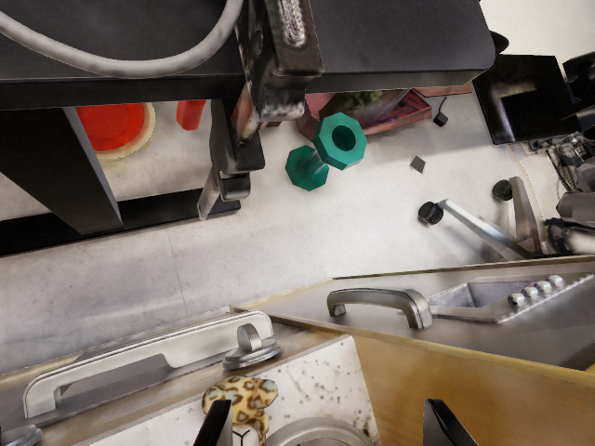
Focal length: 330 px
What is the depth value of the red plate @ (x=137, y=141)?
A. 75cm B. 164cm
A
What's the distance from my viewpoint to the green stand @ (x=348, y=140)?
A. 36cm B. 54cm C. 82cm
C
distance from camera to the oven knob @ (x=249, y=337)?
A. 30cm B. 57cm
A
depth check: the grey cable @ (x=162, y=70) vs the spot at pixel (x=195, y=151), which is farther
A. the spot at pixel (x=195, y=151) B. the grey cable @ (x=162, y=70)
A
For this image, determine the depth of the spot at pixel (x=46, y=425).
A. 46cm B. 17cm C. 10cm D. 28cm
D
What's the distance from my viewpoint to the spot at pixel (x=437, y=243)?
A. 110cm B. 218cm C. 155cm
A
